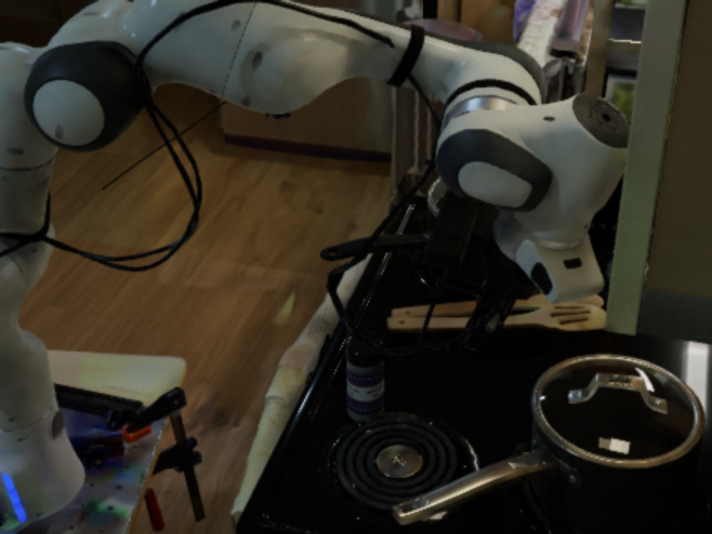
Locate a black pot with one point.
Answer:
(632, 511)

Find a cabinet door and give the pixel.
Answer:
[641,175]

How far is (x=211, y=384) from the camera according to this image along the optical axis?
277.9 cm

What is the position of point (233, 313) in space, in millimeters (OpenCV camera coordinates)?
(-351, 134, 3039)

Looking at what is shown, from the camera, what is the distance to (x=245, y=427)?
2640 millimetres

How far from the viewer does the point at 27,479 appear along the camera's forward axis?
132.4cm

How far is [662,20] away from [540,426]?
683 millimetres

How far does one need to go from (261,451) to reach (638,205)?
891mm

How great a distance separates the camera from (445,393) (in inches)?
53.68

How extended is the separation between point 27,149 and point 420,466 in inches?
22.24

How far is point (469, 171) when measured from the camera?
1.018 m

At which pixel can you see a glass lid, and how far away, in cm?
[620, 411], 112.4 cm

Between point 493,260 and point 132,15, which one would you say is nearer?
point 132,15

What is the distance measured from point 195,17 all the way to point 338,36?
14.2 centimetres

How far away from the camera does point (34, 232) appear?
1190 millimetres

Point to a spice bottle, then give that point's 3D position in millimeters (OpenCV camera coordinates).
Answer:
(370, 378), at (17, 134, 1276)

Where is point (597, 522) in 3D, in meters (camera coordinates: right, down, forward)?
(0.252, 0.268, 1.126)

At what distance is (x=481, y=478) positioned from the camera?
1.077 meters

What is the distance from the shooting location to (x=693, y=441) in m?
1.097

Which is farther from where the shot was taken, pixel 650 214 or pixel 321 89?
pixel 321 89

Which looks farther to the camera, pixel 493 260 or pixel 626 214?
pixel 493 260
